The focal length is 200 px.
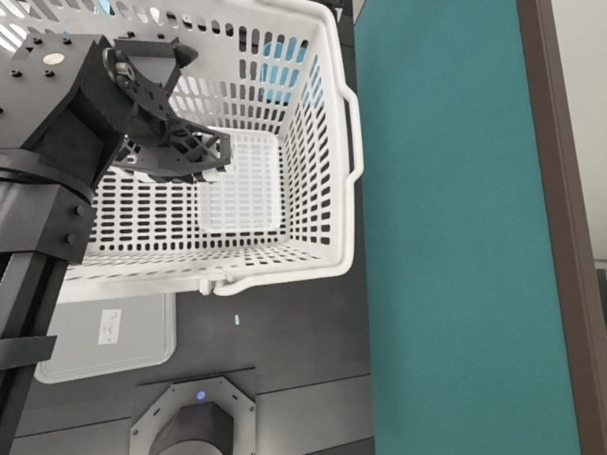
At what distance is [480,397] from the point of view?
354 mm

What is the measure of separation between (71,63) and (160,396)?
0.473 metres

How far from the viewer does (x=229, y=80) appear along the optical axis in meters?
0.328

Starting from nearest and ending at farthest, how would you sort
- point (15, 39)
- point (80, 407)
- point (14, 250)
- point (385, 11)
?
point (14, 250), point (80, 407), point (15, 39), point (385, 11)

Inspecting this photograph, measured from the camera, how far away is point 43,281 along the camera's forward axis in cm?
9.7

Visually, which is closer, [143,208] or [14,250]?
[14,250]

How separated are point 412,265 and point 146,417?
1.997 ft

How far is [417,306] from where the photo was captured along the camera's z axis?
0.491 metres

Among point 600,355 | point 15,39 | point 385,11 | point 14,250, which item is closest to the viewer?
point 14,250

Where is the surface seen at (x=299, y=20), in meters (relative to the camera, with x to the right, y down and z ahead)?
(-0.004, -0.257, 0.254)

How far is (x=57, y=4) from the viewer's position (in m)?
0.398

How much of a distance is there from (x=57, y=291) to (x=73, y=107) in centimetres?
11.1

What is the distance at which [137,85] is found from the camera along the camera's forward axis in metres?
0.161

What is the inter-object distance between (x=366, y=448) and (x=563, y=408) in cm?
36.9

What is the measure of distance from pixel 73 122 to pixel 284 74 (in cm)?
46.4

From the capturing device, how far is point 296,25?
0.258 m

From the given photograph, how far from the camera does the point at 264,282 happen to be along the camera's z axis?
198mm

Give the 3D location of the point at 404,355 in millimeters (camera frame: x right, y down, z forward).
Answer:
(264, 335, 534)

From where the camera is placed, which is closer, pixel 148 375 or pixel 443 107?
pixel 148 375

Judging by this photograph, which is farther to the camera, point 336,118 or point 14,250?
point 336,118

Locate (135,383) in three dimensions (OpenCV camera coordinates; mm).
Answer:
(-300, 279, 364)

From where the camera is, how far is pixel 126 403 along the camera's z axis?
0.358 metres

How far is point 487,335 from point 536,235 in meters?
0.181
